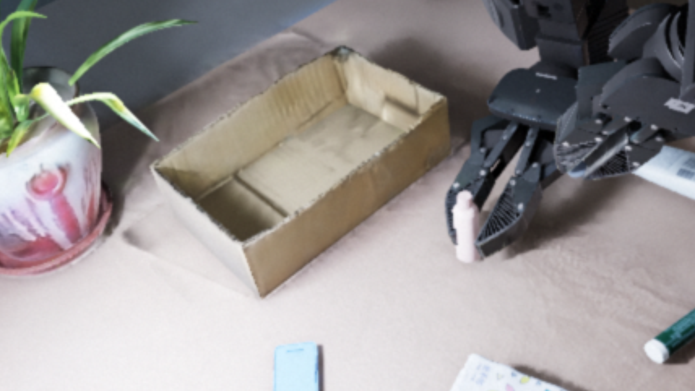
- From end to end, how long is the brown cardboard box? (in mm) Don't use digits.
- two hundred seventy millimetres
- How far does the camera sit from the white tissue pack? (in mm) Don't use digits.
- four hundred ninety-six millimetres
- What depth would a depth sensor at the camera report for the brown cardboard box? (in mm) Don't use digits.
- seven hundred seventy-four millimetres
